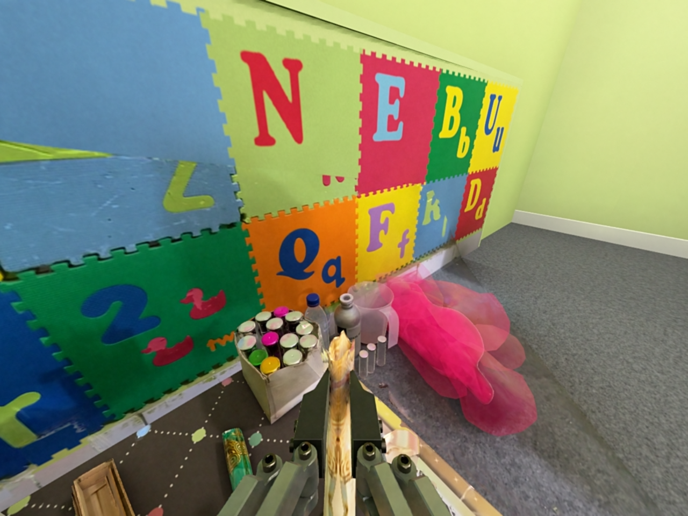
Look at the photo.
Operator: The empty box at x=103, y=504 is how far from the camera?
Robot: 21.0 centimetres.
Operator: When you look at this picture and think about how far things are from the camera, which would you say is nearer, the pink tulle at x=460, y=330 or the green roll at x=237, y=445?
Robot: The green roll.
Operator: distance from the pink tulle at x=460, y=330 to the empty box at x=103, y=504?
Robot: 62.3 centimetres.
